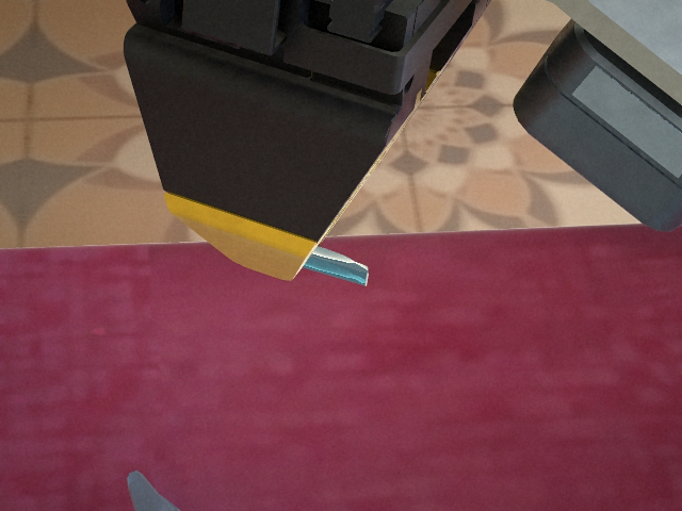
1. What's the range from the camera to the blue strip at pixel (333, 265) (centimeters)?
44.9 centimetres.
2. Can you tell how far the surface at (351, 21) is from the camera (centimeters)?
36.6 centimetres.
3. Is the surface at (271, 261) farther from the camera than the surface at (159, 322), or is it the other way around?
The surface at (159, 322).
4. Need to know if the surface at (320, 338) is further from the camera than the surface at (236, 154). Write 1 for yes and 0 for no.
1
